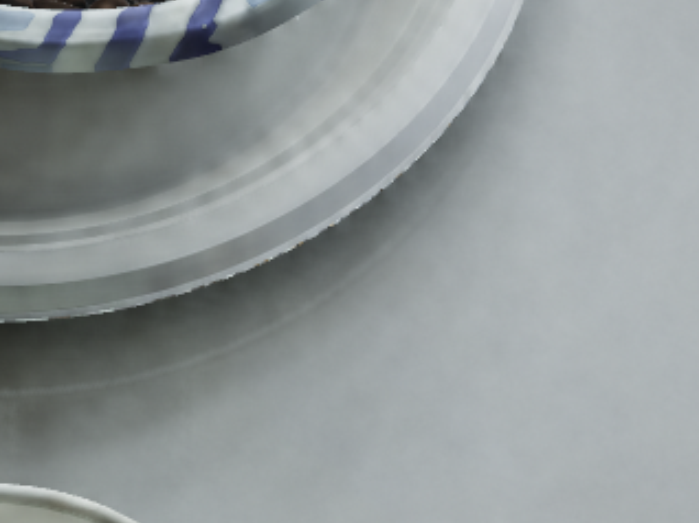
Q: How far away from the viewer does pixel (196,352) sit? Measure in cm. Roughly is fine.
A: 81 cm
Q: At what distance from the camera does pixel (407,440) appear? Measure in cm. Roughly is fine.
A: 80 cm
Q: is the camera less than 100 cm away from pixel (36,394)
A: yes
Q: How far does the camera sit from pixel (42,418)? Measure in cm. Roughly is fine.
A: 80 cm
